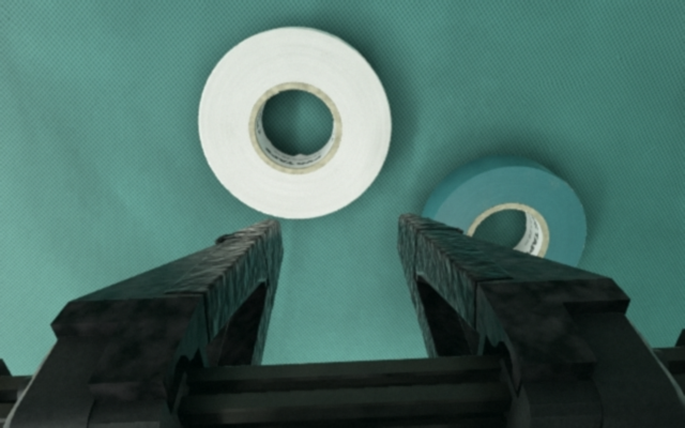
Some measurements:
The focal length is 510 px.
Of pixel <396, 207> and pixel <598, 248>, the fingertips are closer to pixel <396, 207>.
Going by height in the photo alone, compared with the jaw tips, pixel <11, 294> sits lower.
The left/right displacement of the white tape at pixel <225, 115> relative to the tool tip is 4cm left.
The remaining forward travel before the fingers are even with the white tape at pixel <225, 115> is 5cm.
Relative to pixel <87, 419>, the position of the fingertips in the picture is higher.
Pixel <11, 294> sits 18cm from the gripper's fingertips.
